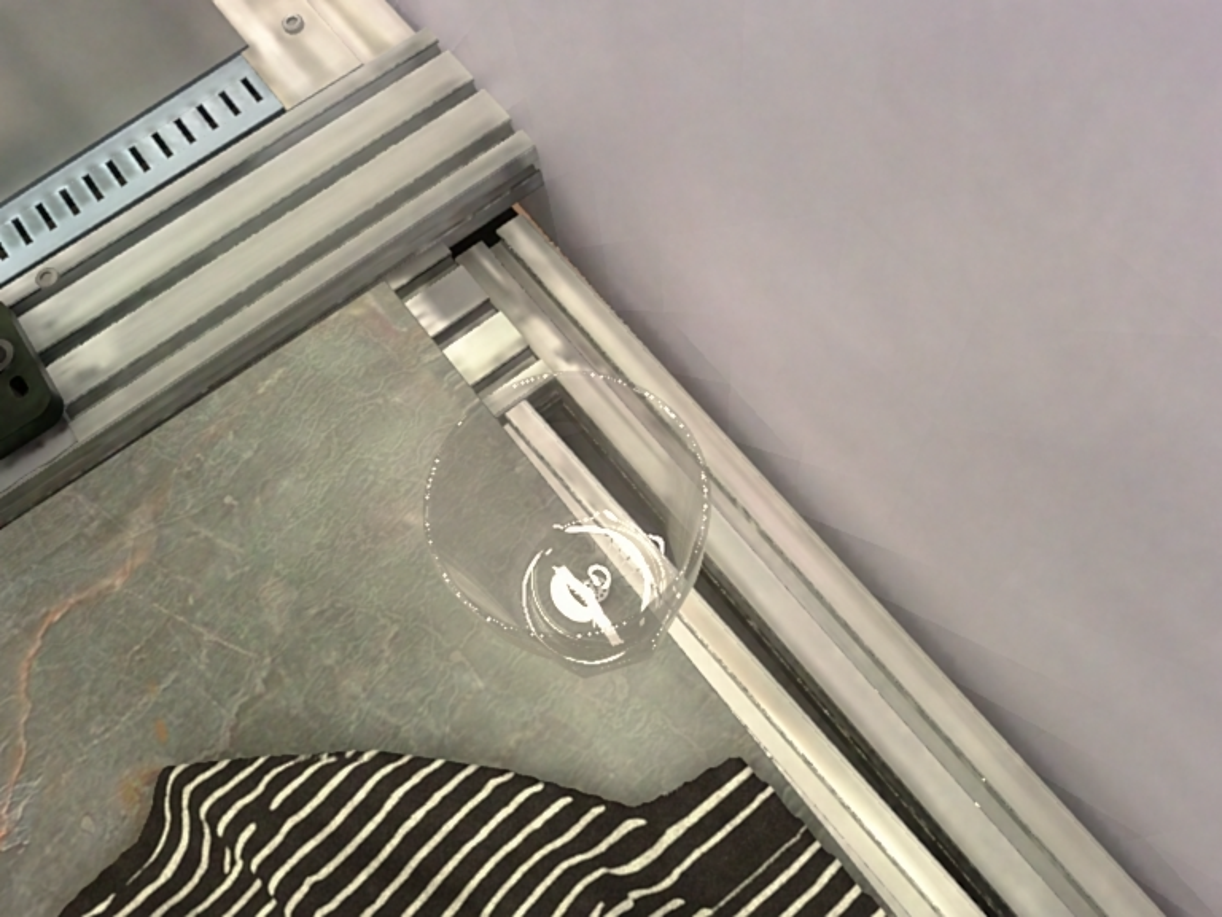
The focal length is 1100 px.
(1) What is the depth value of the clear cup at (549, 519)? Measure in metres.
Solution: 0.398 m.
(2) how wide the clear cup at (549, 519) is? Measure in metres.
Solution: 0.085 m.
